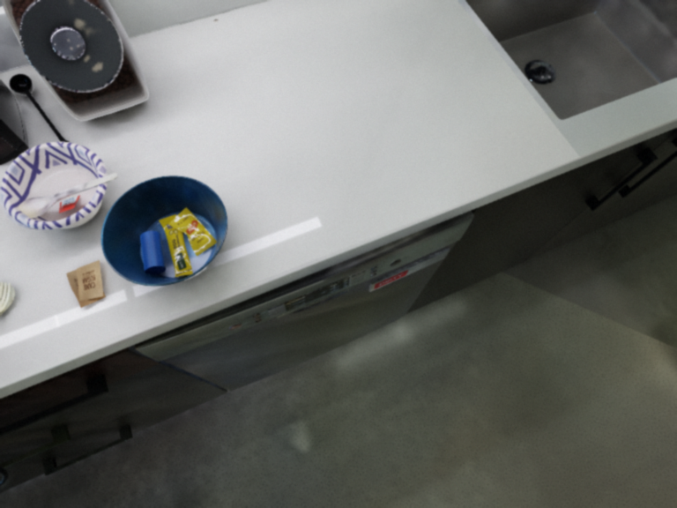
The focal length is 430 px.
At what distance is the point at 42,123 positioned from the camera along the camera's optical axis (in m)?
0.76

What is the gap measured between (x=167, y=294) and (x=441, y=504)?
112.1 cm

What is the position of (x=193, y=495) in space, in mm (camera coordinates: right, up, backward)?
(-438, -729, -1290)

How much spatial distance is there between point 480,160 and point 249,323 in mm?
498

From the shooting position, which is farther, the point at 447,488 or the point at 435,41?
the point at 447,488

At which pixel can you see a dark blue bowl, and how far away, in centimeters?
[127, 260], 62.6 centimeters

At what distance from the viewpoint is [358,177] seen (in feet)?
2.41

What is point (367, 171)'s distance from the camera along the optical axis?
29.16 inches

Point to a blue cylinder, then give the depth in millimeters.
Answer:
[153, 246], 638 millimeters

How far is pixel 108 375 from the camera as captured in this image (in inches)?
28.41

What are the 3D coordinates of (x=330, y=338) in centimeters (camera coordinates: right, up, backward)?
(-2.3, -23.1, -117.0)

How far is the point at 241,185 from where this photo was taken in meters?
0.72

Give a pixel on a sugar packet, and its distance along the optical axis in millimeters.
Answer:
(93, 276), 639 millimeters

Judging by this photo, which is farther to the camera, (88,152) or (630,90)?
(630,90)

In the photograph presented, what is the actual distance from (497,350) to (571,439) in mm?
350

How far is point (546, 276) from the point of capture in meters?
1.61

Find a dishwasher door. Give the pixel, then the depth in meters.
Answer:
[244,354], 0.951 meters

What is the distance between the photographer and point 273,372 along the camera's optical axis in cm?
129.2

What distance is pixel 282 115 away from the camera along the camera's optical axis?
782mm

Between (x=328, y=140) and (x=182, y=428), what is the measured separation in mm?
1077

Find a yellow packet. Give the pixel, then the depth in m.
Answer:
(180, 223), 0.676 m

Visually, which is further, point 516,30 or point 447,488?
point 447,488
